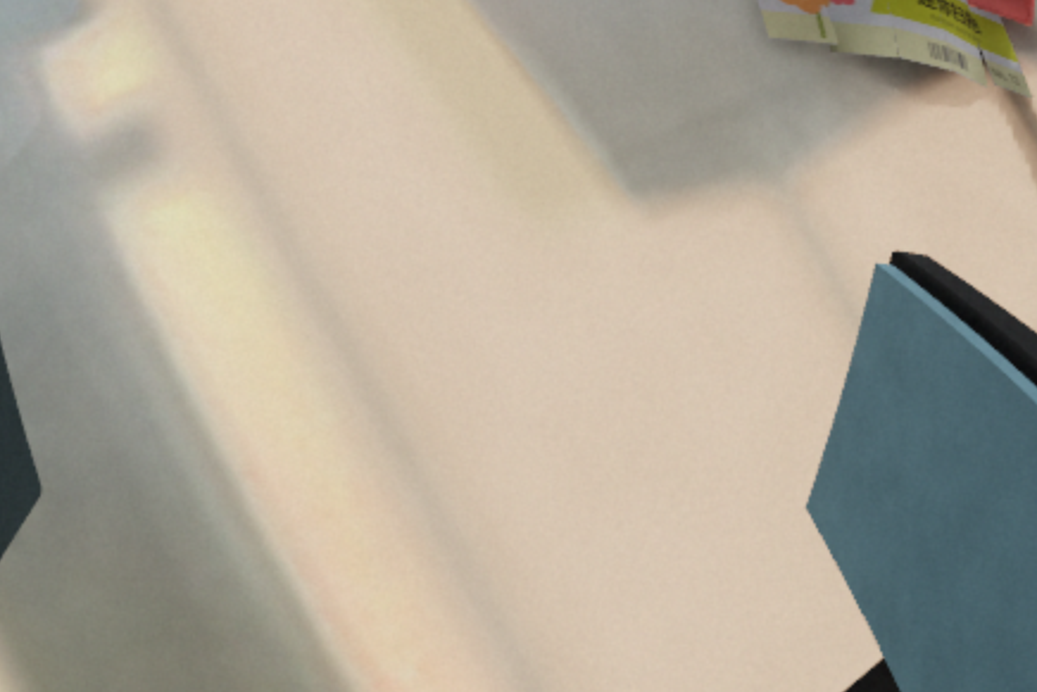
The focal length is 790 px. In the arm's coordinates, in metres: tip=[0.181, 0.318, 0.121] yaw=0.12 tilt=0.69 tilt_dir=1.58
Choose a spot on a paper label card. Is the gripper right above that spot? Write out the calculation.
Paper label card: pixel (931, 10)
Where the gripper would land: (386, 467)
Gap right in the picture: about 0.171 m
Gap up in the picture: about 0.154 m
Picture right, in the arm's axes = (cos(yaw), sin(yaw)) = (cos(0.12), sin(0.12)) = (0.993, 0.120)
Picture up, in the arm's axes = (-sin(yaw), cos(yaw)) = (-0.120, 0.993)
Move = gap right * picture right + gap up * picture up = 0.171 * (0.993, 0.120) + 0.154 * (-0.120, 0.993) = (0.151, 0.173) m
Goal = tip + move = (0.181, 0.318) + (0.151, 0.173) = (0.332, 0.491) m
Distance to move = sqrt(0.151^2 + 0.173^2) = 0.230 m
Lined up (within 0.02 m)? 0.230 >= 0.02, so no
